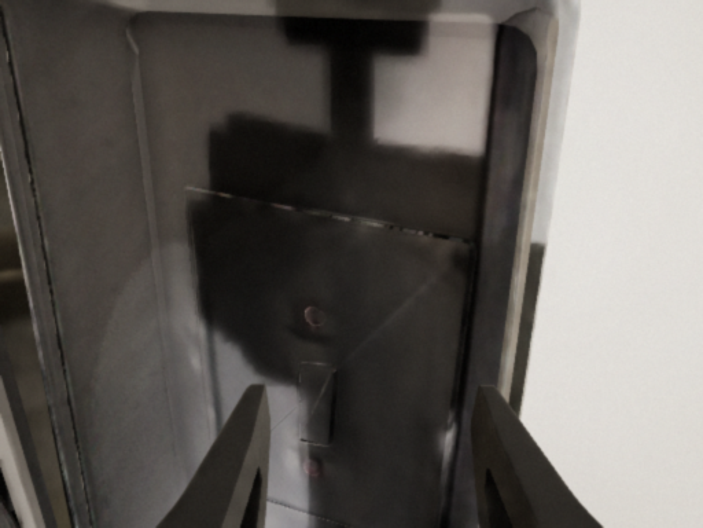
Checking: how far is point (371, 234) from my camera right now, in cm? 21.7 centimetres
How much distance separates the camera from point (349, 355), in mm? 243 millimetres
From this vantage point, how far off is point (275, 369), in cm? 26.4 centimetres
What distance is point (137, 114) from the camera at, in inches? 9.8 inches
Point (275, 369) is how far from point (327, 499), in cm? 6.6 centimetres
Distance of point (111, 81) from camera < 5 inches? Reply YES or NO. NO
